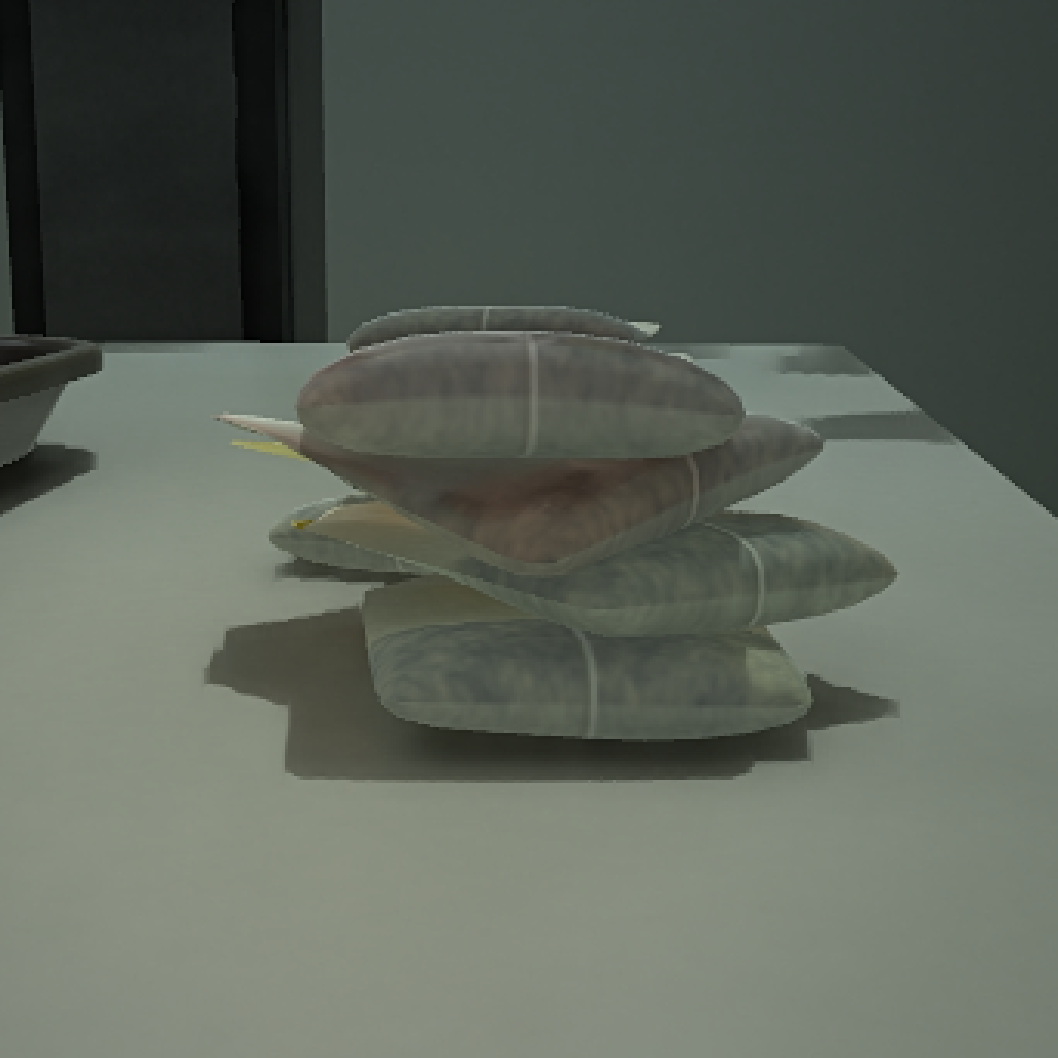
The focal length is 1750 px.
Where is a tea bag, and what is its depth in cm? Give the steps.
Pixel: (484, 651)
Endpoints: (365, 638), (807, 710)
Apparent size = √((807 − 365)² + (710 − 638)²) = 448 px
Real size ≈ 4.2 cm
Distance = focal length × real size / apparent size = 1750 × 4.2 / 448 = 16.4 cm
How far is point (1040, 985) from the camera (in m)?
0.105
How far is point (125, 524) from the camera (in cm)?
26.6
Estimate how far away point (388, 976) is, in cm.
10.7
